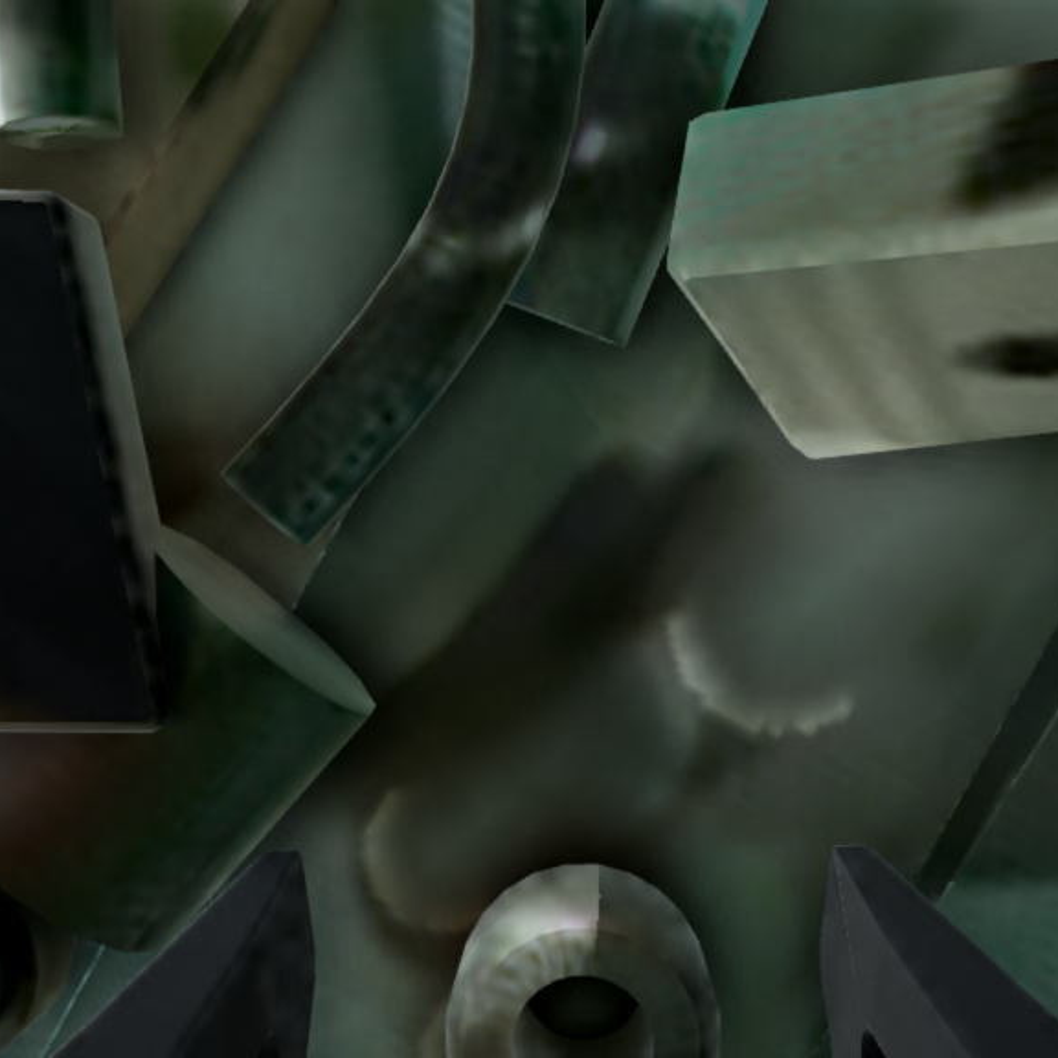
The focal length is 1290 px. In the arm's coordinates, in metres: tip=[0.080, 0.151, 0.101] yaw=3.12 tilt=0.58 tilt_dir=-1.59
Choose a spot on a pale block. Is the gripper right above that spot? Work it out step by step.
Pale block: pixel (866, 212)
Spot straight below the gripper: (566, 872)
Gap right in the picture ≈ 0.022 m
Gap up in the picture ≈ 0.051 m
Picture right, in the arm's axes = (cos(yaw), sin(yaw)) = (cos(3.12), sin(3.12)) = (-1.000, 0.022)
Picture up, in the arm's axes = (-sin(yaw), cos(yaw)) = (-0.022, -1.000)
Move = gap right * picture right + gap up * picture up = 0.022 * (-1.000, 0.022) + 0.051 * (-0.022, -1.000) = (-0.023, -0.051) m
New position = tip + move = (0.080, 0.151) + (-0.023, -0.051) = (0.057, 0.100) m
Distance to move = sqrt((-0.023)^2 + (-0.051)^2) = 0.056 m
Lined up (within 0.02 m)? 0.056 >= 0.02, so no
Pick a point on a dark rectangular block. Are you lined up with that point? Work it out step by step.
Dark rectangular block: pixel (35, 454)
Spot straight below the gripper: (566, 872)
Gap right in the picture ≈ -0.040 m
Gap up in the picture ≈ 0.038 m
Picture right, in the arm's axes = (cos(yaw), sin(yaw)) = (cos(3.12), sin(3.12)) = (-1.000, 0.022)
Picture up, in the arm's axes = (-sin(yaw), cos(yaw)) = (-0.022, -1.000)
Move = gap right * picture right + gap up * picture up = -0.040 * (-1.000, 0.022) + 0.038 * (-0.022, -1.000) = (0.039, -0.039) m
New position = tip + move = (0.080, 0.151) + (0.039, -0.039) = (0.119, 0.112) m
Distance to move = sqrt(0.039^2 + (-0.039)^2) = 0.055 m
Lined up (within 0.02 m)? 0.055 >= 0.02, so no
